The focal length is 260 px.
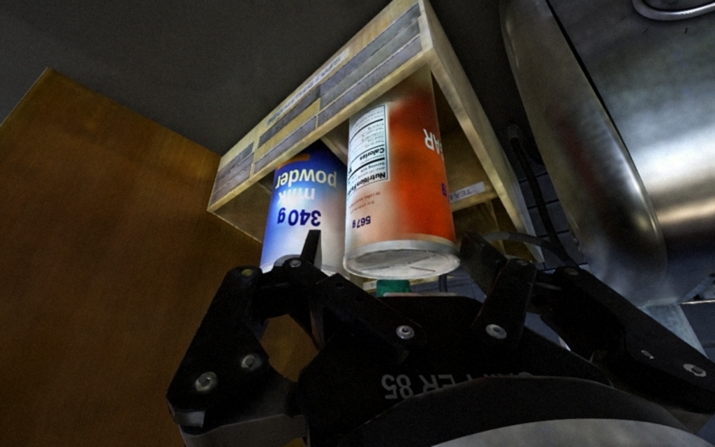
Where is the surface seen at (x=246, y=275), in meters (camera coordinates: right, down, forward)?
(-0.044, 0.020, 0.104)

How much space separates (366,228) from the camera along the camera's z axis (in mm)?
158

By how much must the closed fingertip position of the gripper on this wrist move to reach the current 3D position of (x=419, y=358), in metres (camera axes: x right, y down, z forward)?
(-0.004, 0.028, -0.103)

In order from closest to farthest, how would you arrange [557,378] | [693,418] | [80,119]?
[557,378]
[693,418]
[80,119]

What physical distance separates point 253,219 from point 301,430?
12.97 inches

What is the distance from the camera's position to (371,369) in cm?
6.9

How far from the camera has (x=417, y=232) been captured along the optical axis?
0.148 m

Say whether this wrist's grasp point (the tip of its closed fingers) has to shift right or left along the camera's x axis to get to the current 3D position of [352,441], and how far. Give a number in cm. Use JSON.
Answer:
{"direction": "left", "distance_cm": 2.1}

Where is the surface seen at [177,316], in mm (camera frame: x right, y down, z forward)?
(-182, 94, 267)

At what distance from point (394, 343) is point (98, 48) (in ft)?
1.122

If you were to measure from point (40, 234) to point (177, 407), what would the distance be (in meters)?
0.268

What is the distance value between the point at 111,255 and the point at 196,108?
16.9 centimetres

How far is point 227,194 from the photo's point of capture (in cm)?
29.2

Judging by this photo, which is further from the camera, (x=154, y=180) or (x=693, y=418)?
(x=154, y=180)

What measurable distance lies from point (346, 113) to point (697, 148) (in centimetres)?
17.6

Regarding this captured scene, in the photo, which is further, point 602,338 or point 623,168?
point 623,168

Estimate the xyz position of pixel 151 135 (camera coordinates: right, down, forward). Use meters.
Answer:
(-0.233, -0.099, 0.298)

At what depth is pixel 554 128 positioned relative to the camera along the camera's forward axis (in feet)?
0.463

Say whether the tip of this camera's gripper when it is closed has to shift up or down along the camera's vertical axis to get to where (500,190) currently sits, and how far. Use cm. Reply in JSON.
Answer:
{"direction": "up", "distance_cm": 3.6}

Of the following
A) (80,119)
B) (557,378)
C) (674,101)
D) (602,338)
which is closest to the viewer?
(557,378)

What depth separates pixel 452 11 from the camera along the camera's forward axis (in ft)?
0.687

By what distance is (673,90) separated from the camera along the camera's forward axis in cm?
11.1

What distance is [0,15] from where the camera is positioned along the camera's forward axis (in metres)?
0.209

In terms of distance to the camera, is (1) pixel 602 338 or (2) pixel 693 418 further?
(1) pixel 602 338

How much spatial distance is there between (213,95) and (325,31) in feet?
0.449

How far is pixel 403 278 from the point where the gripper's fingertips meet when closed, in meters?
0.054

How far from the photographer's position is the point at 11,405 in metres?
0.179
